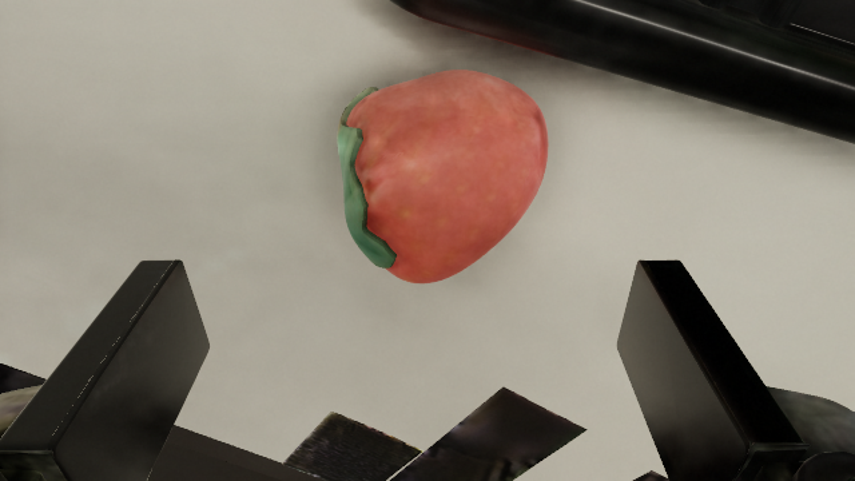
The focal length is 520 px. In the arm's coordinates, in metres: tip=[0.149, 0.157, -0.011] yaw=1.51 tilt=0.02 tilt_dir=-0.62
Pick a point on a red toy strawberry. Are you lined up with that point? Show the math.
Red toy strawberry: at (428, 143)
Spot straight below the gripper: (414, 221)
Gap right in the image ≈ 0.003 m
Gap up in the image ≈ 0.016 m
Image right, in the arm's axes = (cos(yaw), sin(yaw)) = (cos(1.51), sin(1.51)) = (0.061, 0.998)
Image up, in the arm's axes = (-sin(yaw), cos(yaw)) = (-0.998, 0.061)
Move = gap right × image right + gap up × image up = 0.003 × (0.061, 0.998) + 0.016 × (-0.998, 0.061) = (-0.016, 0.004) m
New position = tip + move = (0.149, 0.157) + (-0.016, 0.004) = (0.133, 0.161) m
Length of the move = √((-0.016)² + 0.004²) = 0.016 m
Lined up (within 0.02 m)? 0.016 < 0.02, so yes
